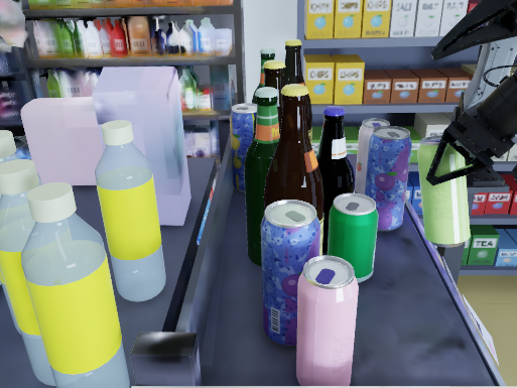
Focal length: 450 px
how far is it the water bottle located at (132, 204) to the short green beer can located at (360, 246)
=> Just about 30.0 cm.
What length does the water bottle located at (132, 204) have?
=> Around 24.4 cm, longest side.
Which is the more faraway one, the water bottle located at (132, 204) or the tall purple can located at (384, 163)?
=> The tall purple can lies farther out.
